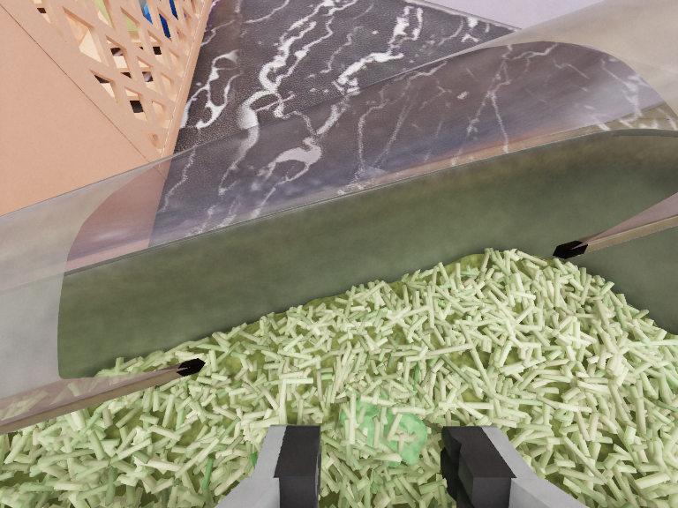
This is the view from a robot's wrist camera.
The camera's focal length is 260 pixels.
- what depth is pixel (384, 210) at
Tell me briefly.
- Maybe 6.3 centimeters.
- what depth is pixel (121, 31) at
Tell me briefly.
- Maybe 11.2 centimeters.
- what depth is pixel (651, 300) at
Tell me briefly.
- Maybe 9.1 centimeters.
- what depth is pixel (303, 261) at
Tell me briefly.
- Maybe 7.0 centimeters.
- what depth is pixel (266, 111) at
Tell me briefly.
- Maybe 15.9 centimeters.
